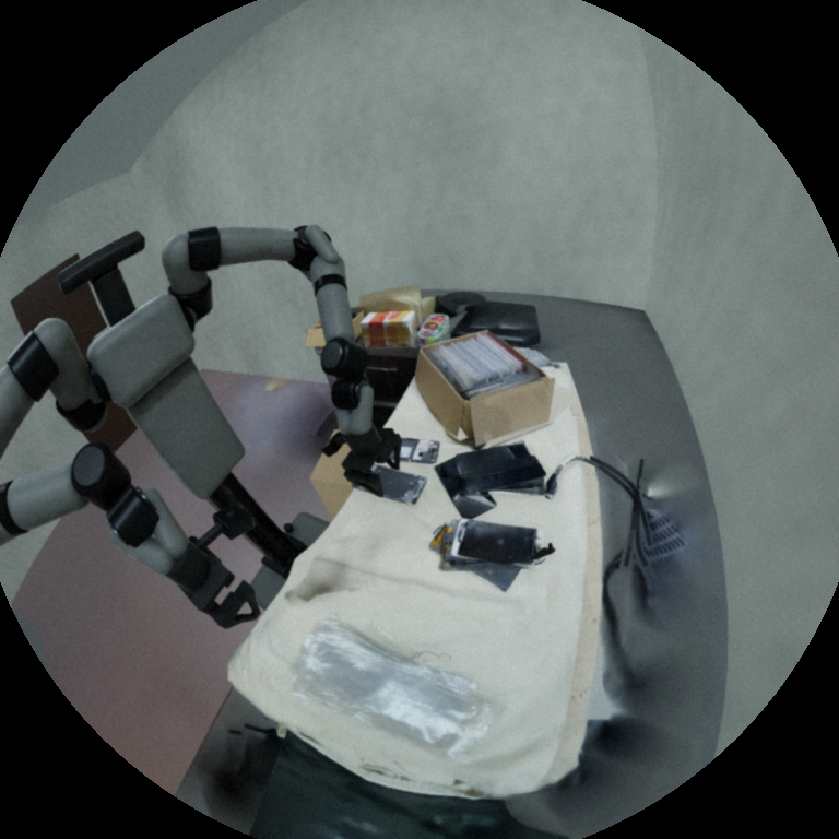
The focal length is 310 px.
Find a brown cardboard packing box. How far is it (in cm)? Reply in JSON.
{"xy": [518, 404], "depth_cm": 66.3}
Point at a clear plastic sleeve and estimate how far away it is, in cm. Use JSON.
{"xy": [418, 716], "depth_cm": 28.2}
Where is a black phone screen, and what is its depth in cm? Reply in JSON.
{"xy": [531, 553], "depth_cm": 46.1}
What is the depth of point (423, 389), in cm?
81.5
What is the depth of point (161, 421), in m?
0.437
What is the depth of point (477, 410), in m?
0.644
